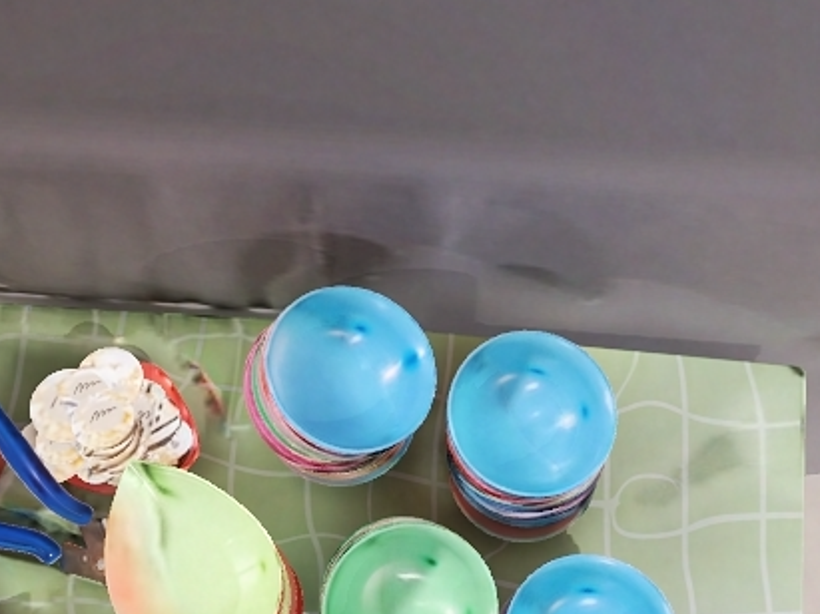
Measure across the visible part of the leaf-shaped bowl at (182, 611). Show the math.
True span ≈ 8.1 cm
Opposite edges: (105, 538), (277, 607)
Span in pixels = √((277 − 105)² + (607 − 538)²) = 185 px
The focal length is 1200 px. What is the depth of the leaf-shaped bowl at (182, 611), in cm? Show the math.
Distance = focal length × true span ÷ span in pixels = 1200 × 8.1 ÷ 185 = 52.5 cm
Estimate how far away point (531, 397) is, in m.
0.564
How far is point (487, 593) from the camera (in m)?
0.542
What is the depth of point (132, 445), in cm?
61.7
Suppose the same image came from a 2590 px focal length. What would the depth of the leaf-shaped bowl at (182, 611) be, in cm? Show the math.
Distance = focal length × true span ÷ span in pixels = 2590 × 8.1 ÷ 185 = 113.4 cm
